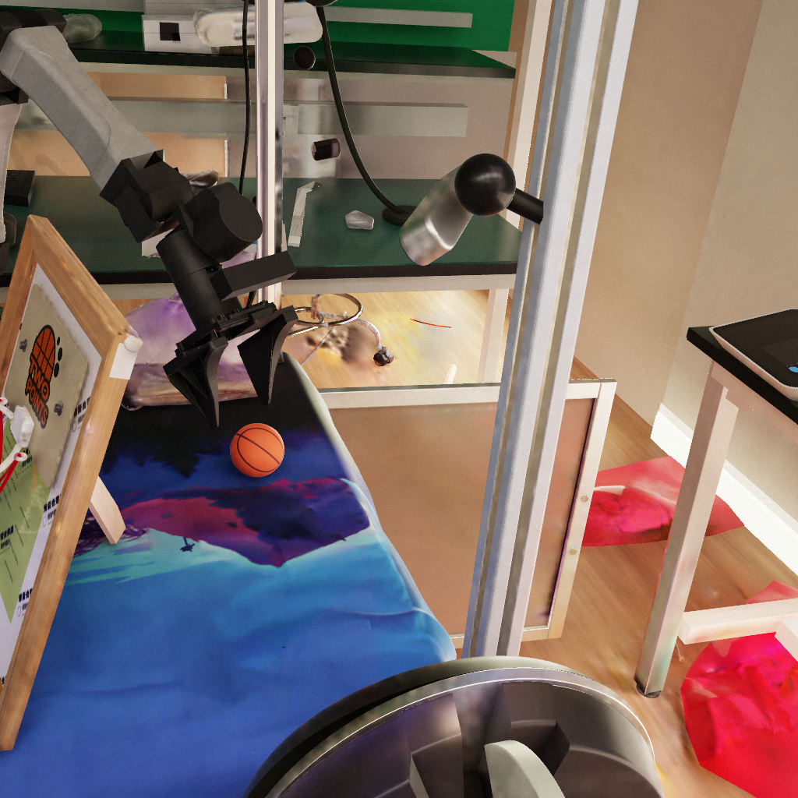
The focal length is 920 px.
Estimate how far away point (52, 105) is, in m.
0.98
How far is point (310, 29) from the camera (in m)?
1.62
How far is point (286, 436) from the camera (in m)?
1.14
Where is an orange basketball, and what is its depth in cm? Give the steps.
Position in the image: (250, 454)
Opposite edges: (230, 450), (284, 450)
Apparent span = 284 − 230 = 54 px
Real span ≈ 6.0 cm
Depth = focal length × real span ÷ apparent span = 920 × 6.0 ÷ 54 = 102.2 cm
